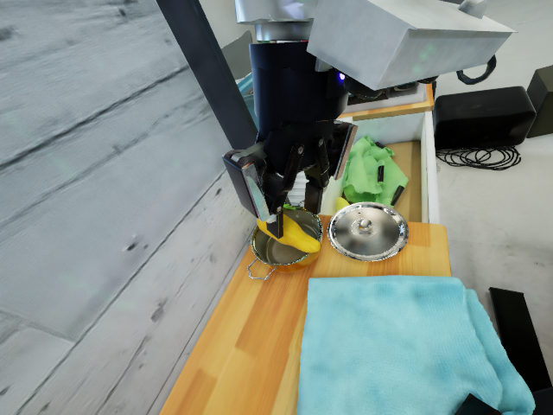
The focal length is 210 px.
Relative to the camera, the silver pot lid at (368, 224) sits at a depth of 27.2 cm.
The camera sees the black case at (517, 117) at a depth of 91.9 cm.
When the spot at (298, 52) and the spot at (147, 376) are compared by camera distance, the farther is the spot at (147, 376).
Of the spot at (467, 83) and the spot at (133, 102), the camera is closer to the spot at (133, 102).
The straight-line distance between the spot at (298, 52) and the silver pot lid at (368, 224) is 21.3 cm.
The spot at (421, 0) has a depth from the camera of 9.6 cm.
